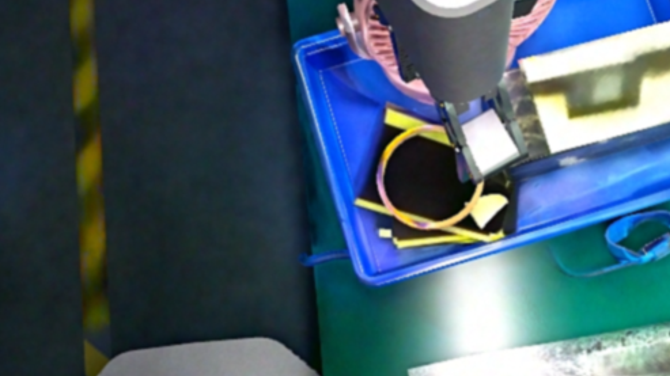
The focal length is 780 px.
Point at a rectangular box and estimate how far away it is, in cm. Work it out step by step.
Position in the image: (600, 102)
Endpoints: (605, 38), (630, 131)
Size in the image = sqrt((630 - 605)^2 + (131 - 38)^2) = 96 px
Actual size ≈ 7.4 cm
Depth = focal length * actual size / size in the image = 780 * 7.4 / 96 = 60.1 cm
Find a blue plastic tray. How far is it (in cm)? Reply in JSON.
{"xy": [330, 67], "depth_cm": 65.3}
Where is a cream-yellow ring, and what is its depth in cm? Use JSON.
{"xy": [465, 211], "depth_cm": 61.7}
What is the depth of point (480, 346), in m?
0.637
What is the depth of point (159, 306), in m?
1.418
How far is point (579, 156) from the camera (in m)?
0.618
